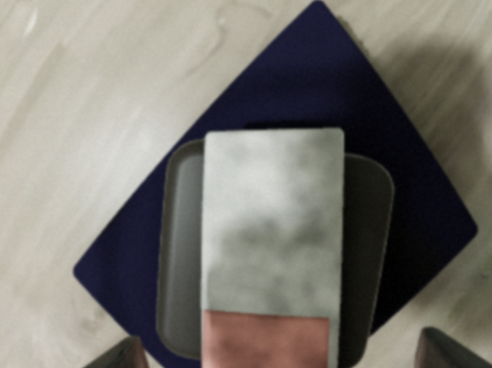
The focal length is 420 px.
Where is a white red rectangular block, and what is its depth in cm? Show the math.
Location: (246, 251)
Opposite edges: (201, 258), (341, 261)
Size in pixels = √((341 − 201)² + (261 − 258)²) = 140 px
True size ≈ 4.7 cm
Distance from the camera = focal length × true size ÷ size in pixels = 420 × 4.7 ÷ 140 = 14.1 cm
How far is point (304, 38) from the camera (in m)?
0.166
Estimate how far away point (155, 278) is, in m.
0.174
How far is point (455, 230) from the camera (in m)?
0.180
